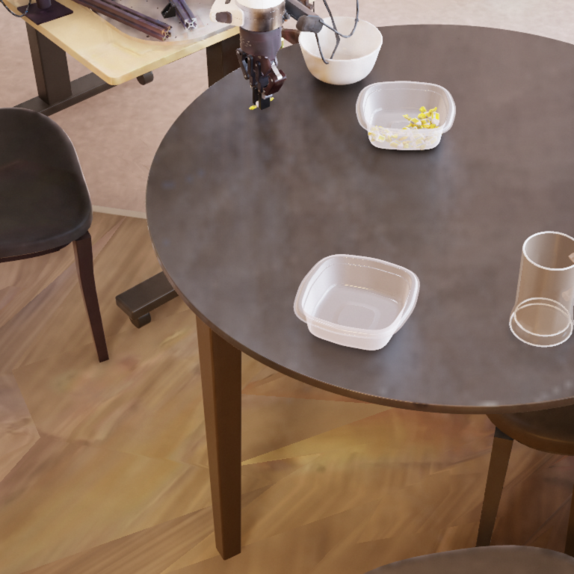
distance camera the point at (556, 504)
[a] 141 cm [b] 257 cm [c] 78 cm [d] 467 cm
[b]
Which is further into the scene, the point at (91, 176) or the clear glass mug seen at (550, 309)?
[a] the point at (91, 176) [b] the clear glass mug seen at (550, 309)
[a]
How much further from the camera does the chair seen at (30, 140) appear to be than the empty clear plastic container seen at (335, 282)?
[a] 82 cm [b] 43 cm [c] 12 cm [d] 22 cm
[a]
